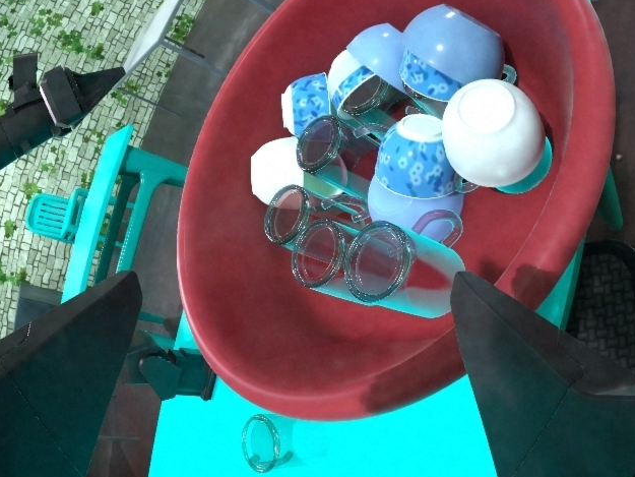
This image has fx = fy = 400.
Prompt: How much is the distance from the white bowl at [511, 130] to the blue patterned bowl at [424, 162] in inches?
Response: As the crow flies, the white bowl at [511, 130] to the blue patterned bowl at [424, 162] is 3.2 inches.

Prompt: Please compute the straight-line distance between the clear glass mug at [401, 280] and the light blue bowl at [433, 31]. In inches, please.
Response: The segment joining the clear glass mug at [401, 280] and the light blue bowl at [433, 31] has a length of 7.5 inches.

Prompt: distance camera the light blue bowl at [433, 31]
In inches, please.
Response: Relative to the camera, the light blue bowl at [433, 31] sits at a depth of 10.6 inches.

